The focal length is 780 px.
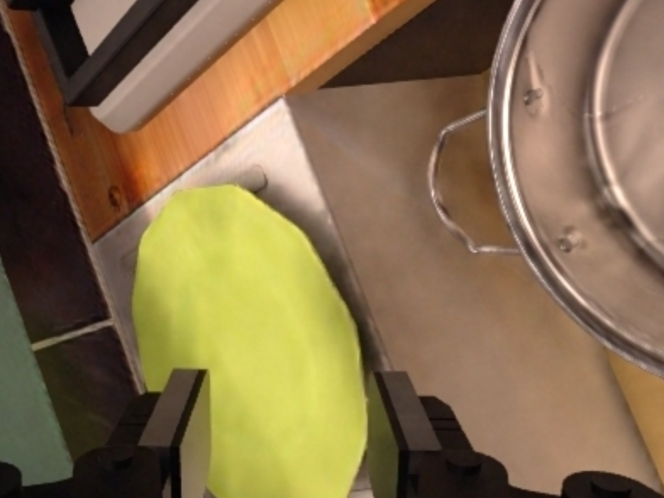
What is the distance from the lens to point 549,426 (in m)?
0.228

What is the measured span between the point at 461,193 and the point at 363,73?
50 millimetres

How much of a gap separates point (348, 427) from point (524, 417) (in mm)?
58

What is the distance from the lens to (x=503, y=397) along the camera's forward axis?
0.218 m

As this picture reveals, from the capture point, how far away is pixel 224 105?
0.213 meters

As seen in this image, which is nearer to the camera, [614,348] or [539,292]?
[614,348]

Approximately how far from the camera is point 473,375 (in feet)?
0.698

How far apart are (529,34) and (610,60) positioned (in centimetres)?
2.9

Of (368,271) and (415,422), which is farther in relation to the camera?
(368,271)

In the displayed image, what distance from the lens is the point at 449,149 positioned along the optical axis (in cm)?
23.9

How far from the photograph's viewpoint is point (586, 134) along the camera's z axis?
7.51 inches

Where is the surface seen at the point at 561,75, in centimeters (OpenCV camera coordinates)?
(5.1, -3.9, 18.2)

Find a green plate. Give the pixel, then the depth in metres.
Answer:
[202, 253], 0.221 metres

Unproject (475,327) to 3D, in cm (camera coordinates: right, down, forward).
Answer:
(4.0, 2.2, 22.0)

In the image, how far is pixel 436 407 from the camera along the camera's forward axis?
14.4 centimetres

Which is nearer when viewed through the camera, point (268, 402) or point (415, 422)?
point (415, 422)

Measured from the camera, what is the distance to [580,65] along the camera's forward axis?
0.607ft

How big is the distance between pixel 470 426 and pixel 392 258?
48 millimetres
